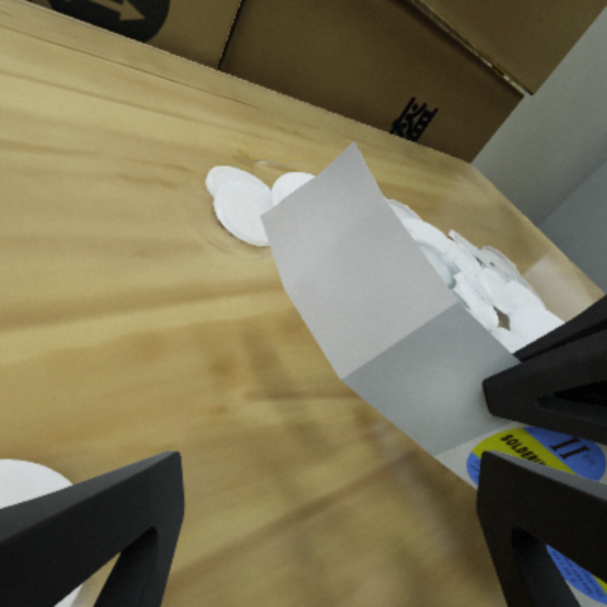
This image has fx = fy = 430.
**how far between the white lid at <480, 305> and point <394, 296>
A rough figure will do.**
Around 0.22 m, point to point.

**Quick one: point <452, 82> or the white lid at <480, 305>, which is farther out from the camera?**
My answer is point <452, 82>.

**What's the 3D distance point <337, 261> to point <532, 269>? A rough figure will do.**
Around 0.51 m, point to point.

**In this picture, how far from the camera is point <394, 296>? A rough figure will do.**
Roughly 0.14 m.

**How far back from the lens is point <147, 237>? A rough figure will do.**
Depth: 0.24 m.

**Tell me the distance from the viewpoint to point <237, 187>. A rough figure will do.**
Roughly 0.30 m.

